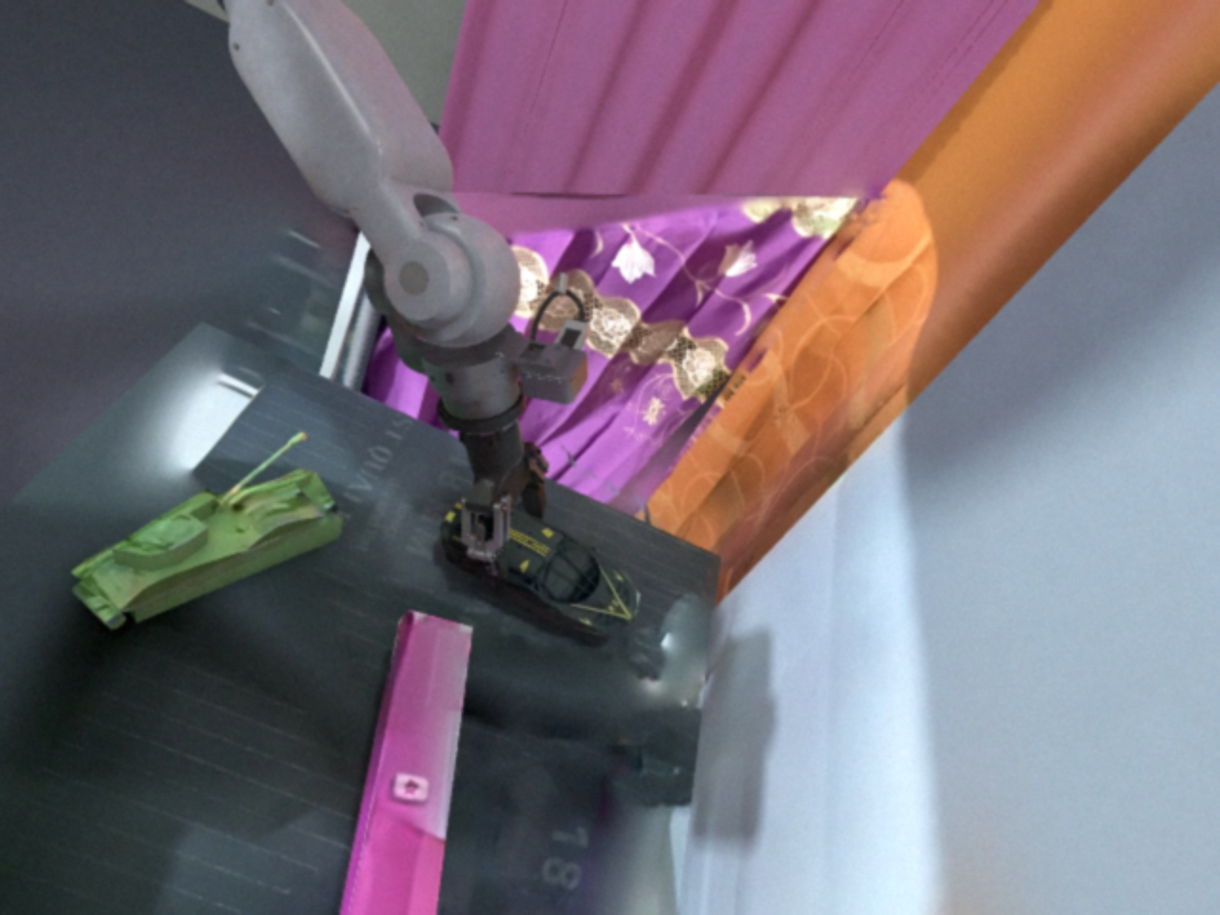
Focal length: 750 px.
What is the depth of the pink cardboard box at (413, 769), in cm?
51.2
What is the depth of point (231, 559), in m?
0.64
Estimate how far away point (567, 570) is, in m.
0.72
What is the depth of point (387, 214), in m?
0.50
